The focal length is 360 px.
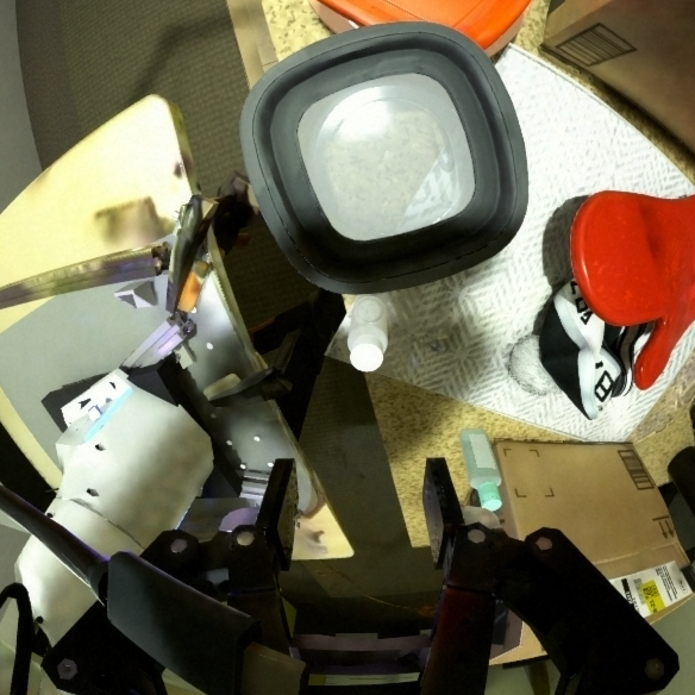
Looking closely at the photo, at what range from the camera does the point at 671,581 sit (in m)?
0.225

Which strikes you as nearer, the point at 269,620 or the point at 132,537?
the point at 269,620

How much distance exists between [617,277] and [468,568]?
0.836 feet

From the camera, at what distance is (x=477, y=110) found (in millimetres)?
189

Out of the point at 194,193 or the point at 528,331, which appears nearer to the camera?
the point at 194,193

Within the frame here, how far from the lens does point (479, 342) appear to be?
1.208 feet

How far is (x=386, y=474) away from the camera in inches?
68.15

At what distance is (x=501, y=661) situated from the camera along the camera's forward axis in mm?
325

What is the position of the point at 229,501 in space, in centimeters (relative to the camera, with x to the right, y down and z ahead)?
(-17.4, 22.4, 47.5)

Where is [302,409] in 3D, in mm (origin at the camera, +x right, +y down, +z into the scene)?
(-81, 113, 643)

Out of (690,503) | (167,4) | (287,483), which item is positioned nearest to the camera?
(287,483)

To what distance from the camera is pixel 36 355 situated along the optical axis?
14.85 inches

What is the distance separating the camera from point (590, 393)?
0.889 feet

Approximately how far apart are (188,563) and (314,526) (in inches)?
18.74

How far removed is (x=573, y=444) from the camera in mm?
426

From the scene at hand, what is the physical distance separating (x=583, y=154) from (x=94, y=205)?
482mm

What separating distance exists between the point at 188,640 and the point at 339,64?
0.263 m
